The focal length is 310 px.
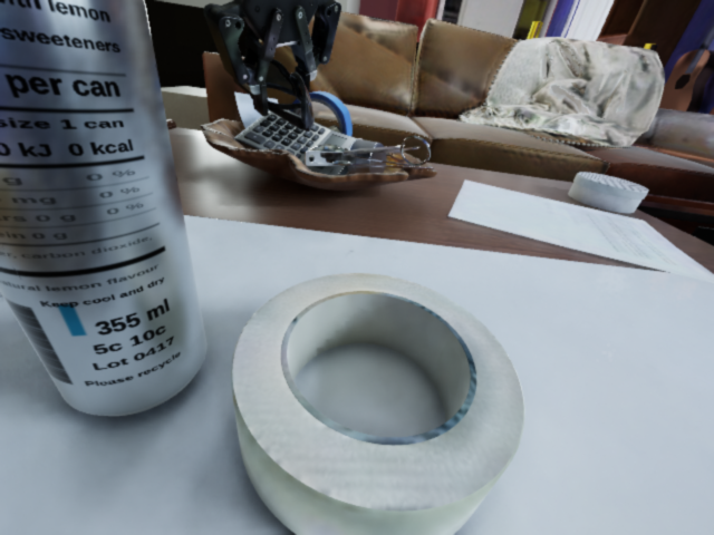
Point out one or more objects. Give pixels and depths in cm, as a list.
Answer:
- wooden bowl (261, 161): 35.2 cm
- white paper sheet (517, 219): 41.4 cm
- white round container (619, 205): 50.1 cm
- whitish tape roll (291, 449): 9.2 cm
- blue tape roll (345, 120): 43.6 cm

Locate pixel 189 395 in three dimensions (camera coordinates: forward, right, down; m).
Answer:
(0.142, -0.077, 0.058)

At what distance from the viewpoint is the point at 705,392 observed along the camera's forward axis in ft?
0.600

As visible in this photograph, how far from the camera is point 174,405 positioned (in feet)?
0.450

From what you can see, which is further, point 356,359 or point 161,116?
point 356,359

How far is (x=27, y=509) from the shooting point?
0.101m

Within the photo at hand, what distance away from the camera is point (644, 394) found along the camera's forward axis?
0.176m

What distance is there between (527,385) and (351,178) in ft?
0.765

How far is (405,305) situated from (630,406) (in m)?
0.134

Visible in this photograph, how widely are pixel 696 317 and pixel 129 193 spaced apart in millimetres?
385

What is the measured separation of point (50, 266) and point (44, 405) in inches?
3.34

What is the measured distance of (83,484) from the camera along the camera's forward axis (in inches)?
4.29

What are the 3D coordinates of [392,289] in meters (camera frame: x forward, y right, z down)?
(0.170, 0.019, 0.012)

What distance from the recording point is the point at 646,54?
145.4cm

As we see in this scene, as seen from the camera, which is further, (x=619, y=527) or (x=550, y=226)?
(x=550, y=226)

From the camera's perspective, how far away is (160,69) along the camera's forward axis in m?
1.692

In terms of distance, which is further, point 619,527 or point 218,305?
point 218,305

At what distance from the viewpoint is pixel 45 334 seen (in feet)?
0.329
